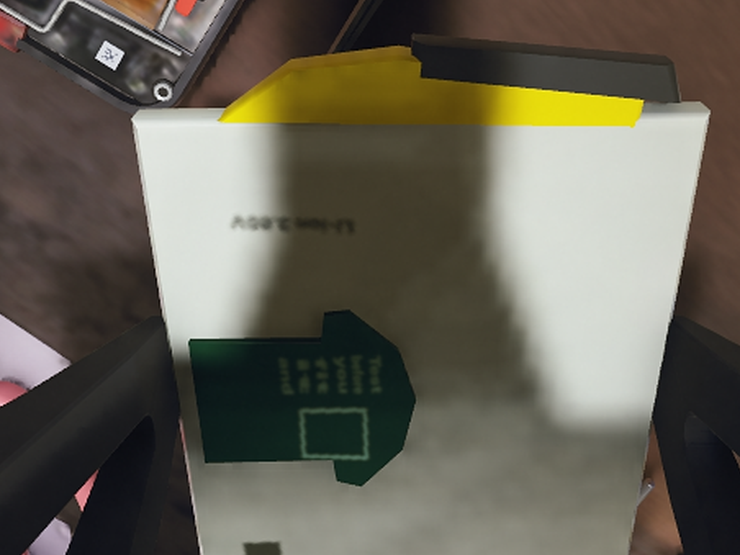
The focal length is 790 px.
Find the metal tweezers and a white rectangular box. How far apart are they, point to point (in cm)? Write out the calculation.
Metal tweezers: at (362, 12), depth ≈ 13.9 cm
White rectangular box: at (406, 320), depth ≈ 10.8 cm
Gap across the image ≈ 5.1 cm
Depth gap = 13.9 - 10.8 = 3.1 cm
Straight-line distance = √(gap across the image² + depth gap²) = √(5.1² + 3.1²) = 6.0 cm
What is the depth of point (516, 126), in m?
0.095
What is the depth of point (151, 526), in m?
0.104
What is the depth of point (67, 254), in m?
0.170
